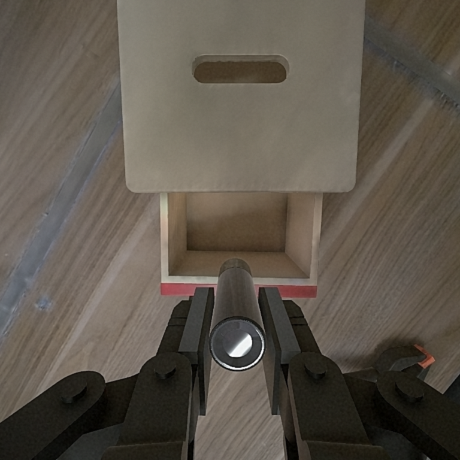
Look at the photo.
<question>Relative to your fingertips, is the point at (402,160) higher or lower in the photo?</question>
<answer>Higher</answer>
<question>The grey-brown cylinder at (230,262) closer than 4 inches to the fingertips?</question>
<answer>Yes</answer>
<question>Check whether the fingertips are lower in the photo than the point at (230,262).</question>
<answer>Yes</answer>
